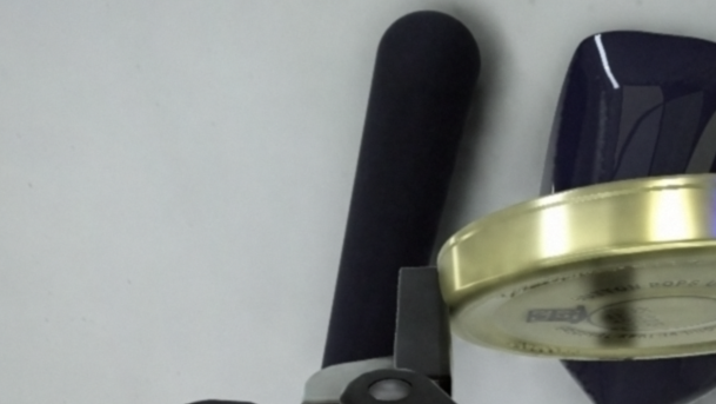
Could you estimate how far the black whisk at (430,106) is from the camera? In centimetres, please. Somewhere near 23.4 centimeters.
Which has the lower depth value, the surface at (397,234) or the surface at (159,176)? the surface at (397,234)
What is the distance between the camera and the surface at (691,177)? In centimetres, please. Approximately 12.6 centimeters.
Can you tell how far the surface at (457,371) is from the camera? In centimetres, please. 29.5 centimeters, roughly.
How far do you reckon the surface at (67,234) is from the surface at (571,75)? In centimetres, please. Around 21.3 centimeters, point to point.
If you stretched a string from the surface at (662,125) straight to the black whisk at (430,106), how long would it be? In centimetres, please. Looks like 5.1 centimeters.
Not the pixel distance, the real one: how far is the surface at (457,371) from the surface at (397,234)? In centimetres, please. Estimated: 6.1 centimeters.
